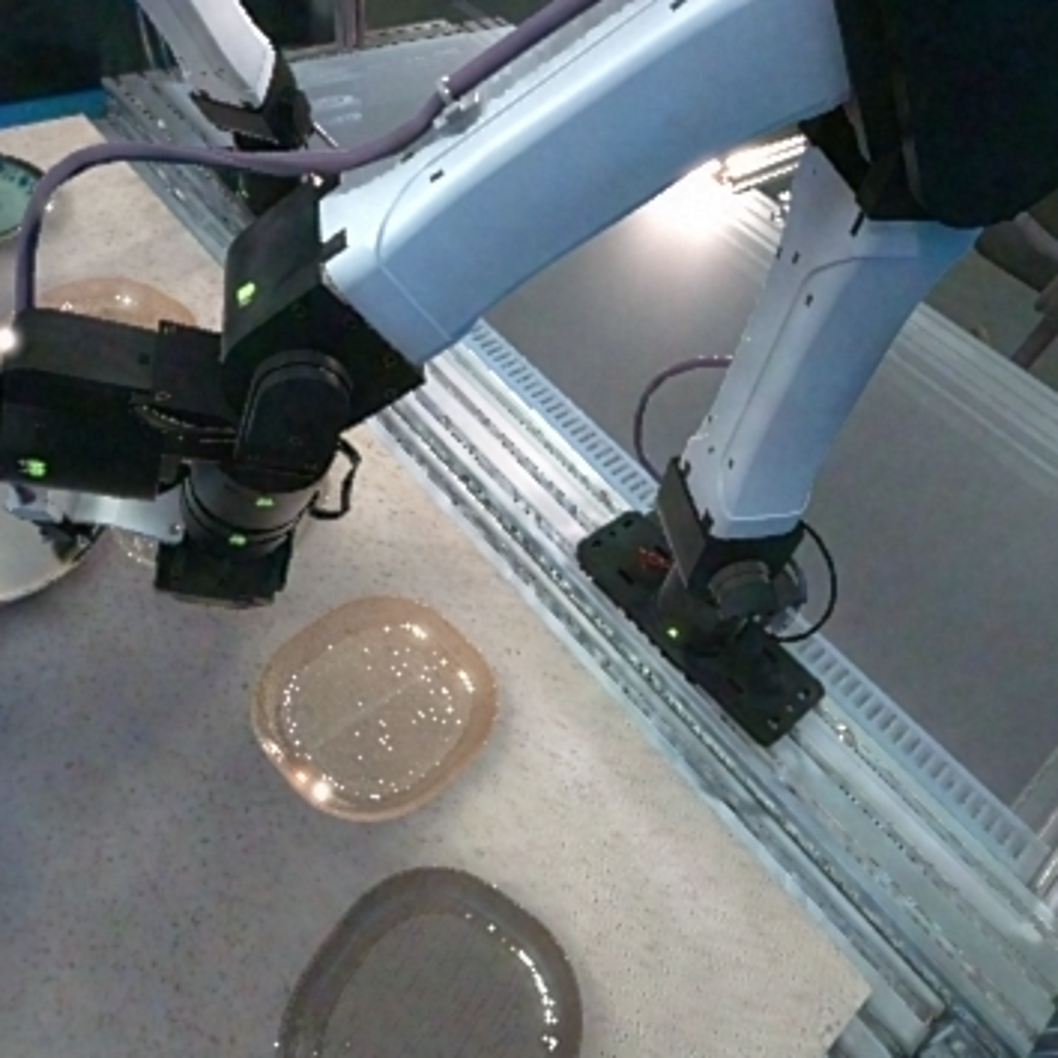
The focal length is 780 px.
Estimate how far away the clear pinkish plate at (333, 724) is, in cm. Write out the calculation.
Real span ≈ 14.3 cm
Edge pixels: (293, 787), (454, 626)
Apparent span = √((454 - 293)² + (787 - 626)²) = 228 px
Distance from the camera = focal length × real span / apparent span = 780 × 14.3 / 228 = 48.9 cm
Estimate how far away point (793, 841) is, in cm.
52.1
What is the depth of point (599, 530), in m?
0.60
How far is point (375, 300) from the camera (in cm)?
26.3
